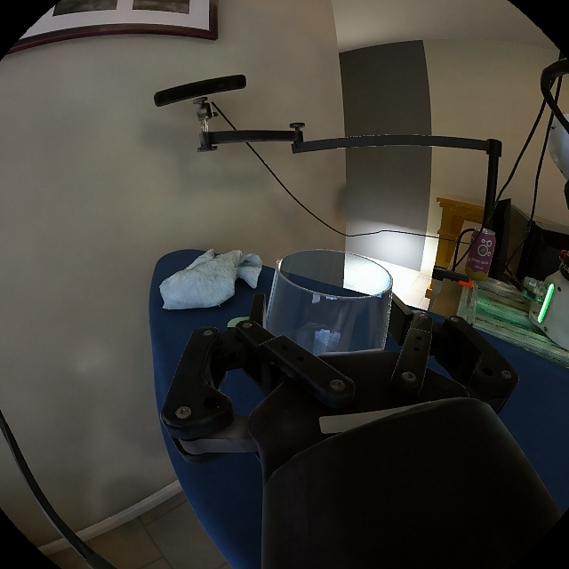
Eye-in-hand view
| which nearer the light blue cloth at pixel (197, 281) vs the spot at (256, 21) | The light blue cloth at pixel (197, 281). |
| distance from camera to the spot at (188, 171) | 48 cm. |
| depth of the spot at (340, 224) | 98 cm. |
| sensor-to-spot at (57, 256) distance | 33 cm. |
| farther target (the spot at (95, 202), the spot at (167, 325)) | The spot at (95, 202). |
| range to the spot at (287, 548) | 3 cm. |
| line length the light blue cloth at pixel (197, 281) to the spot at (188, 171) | 34 cm. |
